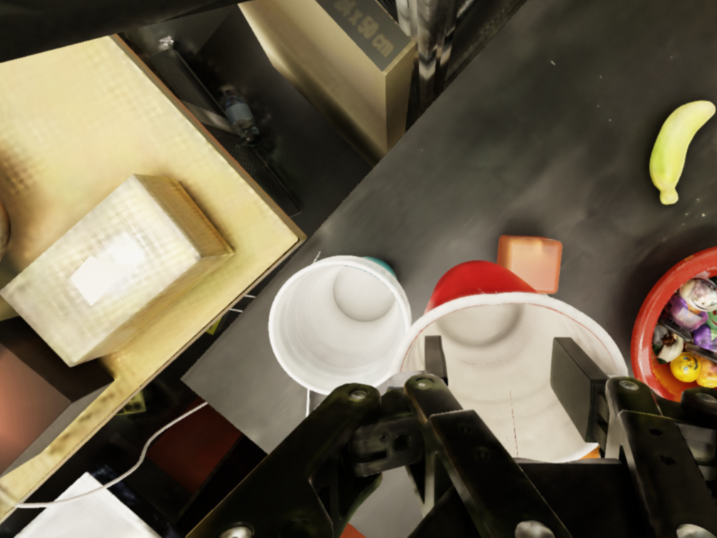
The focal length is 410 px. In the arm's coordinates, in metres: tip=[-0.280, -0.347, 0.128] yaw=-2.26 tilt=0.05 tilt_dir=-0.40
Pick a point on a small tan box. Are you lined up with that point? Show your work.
Small tan box: pixel (53, 296)
Where the gripper would land: (475, 309)
Error right in the picture ≈ -0.345 m
Error up in the picture ≈ -0.022 m, after correcting for the viewing angle (in raw pixels, the point is above the landing spot)
Picture right, in the arm's axes = (cos(yaw), sin(yaw)) = (cos(-2.26), sin(-2.26)) = (-0.636, -0.772)
Picture up, in the arm's axes = (-sin(yaw), cos(yaw)) = (0.772, -0.636)
Move = error right · picture right + error up · picture up = -0.345 · (-0.636, -0.772) + (-0.022) · (0.772, -0.636) = (0.202, 0.280) m
New position = tip + move = (-0.280, -0.347) + (0.202, 0.280) = (-0.078, -0.067) m
Distance to move = √(0.202² + 0.280²) = 0.345 m
Lined up (within 0.02 m)? 0.345 ≥ 0.02, so no
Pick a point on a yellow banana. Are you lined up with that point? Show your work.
Yellow banana: pixel (680, 121)
Where the gripper would land: (475, 309)
Error right in the picture ≈ 0.195 m
Error up in the picture ≈ 0.132 m
Picture right, in the arm's axes = (cos(yaw), sin(yaw)) = (cos(-2.26), sin(-2.26)) = (-0.636, -0.772)
Picture up, in the arm's axes = (-sin(yaw), cos(yaw)) = (0.772, -0.636)
Move = error right · picture right + error up · picture up = 0.195 · (-0.636, -0.772) + 0.132 · (0.772, -0.636) = (-0.022, -0.234) m
New position = tip + move = (-0.280, -0.347) + (-0.022, -0.234) = (-0.302, -0.581) m
Distance to move = √((-0.022)² + (-0.234)²) = 0.235 m
Lined up (within 0.02 m)? 0.235 ≥ 0.02, so no
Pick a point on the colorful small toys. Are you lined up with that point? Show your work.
Colorful small toys: pixel (708, 331)
Where the gripper would land: (475, 309)
Error right in the picture ≈ 0.233 m
Error up in the picture ≈ -0.058 m
Picture right, in the arm's axes = (cos(yaw), sin(yaw)) = (cos(-2.26), sin(-2.26)) = (-0.636, -0.772)
Picture up, in the arm's axes = (-sin(yaw), cos(yaw)) = (0.772, -0.636)
Move = error right · picture right + error up · picture up = 0.233 · (-0.636, -0.772) + (-0.058) · (0.772, -0.636) = (-0.193, -0.143) m
New position = tip + move = (-0.280, -0.347) + (-0.193, -0.143) = (-0.473, -0.490) m
Distance to move = √((-0.193)² + (-0.143)²) = 0.240 m
Lined up (within 0.02 m)? 0.240 ≥ 0.02, so no
